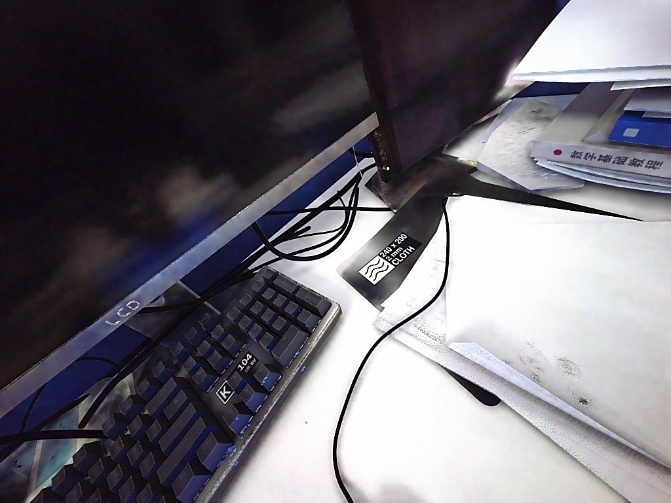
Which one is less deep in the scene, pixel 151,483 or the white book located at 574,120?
pixel 151,483

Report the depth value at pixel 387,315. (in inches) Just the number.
10.3

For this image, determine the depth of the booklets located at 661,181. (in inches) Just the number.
9.4

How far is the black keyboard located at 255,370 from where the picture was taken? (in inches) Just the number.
9.5

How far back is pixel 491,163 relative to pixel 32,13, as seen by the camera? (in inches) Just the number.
8.5

